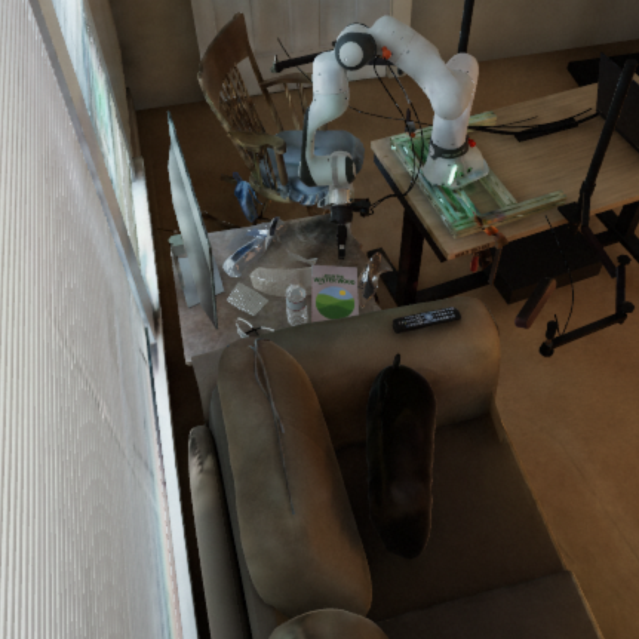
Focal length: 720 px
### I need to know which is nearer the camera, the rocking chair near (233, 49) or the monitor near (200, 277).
The monitor

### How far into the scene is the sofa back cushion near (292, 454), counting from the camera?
1.73 metres

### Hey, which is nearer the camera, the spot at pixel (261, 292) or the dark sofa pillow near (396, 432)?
The dark sofa pillow near (396, 432)

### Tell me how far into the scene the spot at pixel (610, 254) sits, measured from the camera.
3.21 metres

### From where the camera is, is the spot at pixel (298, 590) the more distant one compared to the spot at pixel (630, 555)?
No

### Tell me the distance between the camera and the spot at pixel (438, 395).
2.13 metres

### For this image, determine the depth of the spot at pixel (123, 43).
3.59 metres

